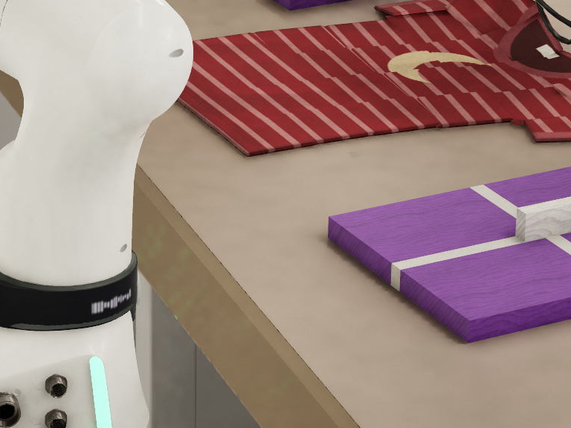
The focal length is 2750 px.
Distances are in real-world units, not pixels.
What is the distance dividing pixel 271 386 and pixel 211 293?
0.517ft

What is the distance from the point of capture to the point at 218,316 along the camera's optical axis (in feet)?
7.322

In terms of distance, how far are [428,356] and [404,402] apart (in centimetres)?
8.1

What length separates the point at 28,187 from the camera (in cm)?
207.1

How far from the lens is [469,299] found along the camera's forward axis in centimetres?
218.5

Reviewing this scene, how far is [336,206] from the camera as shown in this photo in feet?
7.872

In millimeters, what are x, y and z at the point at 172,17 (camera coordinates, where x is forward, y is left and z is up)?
(1992, 82, 142)

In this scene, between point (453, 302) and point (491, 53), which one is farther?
point (491, 53)

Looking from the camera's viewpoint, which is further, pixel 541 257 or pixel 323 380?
pixel 541 257

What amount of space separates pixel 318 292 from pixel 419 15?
0.652 metres

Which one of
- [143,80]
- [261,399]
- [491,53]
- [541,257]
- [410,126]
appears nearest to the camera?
[143,80]

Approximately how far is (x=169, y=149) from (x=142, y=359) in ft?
0.686

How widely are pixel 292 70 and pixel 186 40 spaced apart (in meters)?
0.689

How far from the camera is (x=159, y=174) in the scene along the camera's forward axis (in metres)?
2.456

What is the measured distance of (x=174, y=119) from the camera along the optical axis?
2.578 meters

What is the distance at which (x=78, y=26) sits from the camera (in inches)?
77.85

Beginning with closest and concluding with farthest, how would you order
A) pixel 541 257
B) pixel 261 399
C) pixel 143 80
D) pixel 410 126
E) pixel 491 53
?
pixel 143 80, pixel 261 399, pixel 541 257, pixel 410 126, pixel 491 53

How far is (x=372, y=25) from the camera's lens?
9.208 feet

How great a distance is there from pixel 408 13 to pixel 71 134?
858 mm

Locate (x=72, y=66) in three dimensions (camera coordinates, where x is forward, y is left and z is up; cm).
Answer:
(197.8, 15.3, 10.6)

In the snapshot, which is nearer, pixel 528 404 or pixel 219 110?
pixel 528 404

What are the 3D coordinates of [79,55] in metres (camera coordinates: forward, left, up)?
(1.973, 0.148, 0.114)

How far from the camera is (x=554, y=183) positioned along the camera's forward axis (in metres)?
2.403
